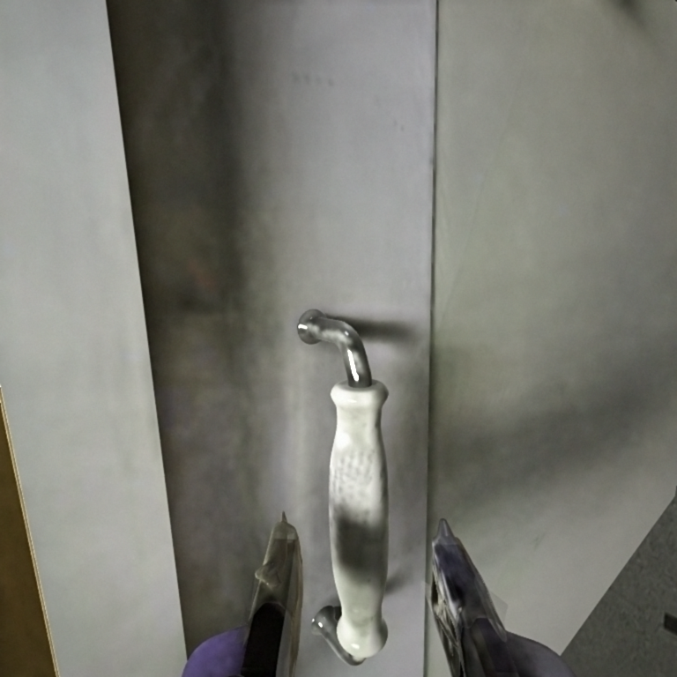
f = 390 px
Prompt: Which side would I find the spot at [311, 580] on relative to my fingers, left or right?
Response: left

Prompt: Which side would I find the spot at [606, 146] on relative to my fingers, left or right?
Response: right

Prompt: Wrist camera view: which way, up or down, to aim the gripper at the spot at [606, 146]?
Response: up

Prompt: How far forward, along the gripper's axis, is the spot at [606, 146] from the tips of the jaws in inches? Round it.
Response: 8 inches

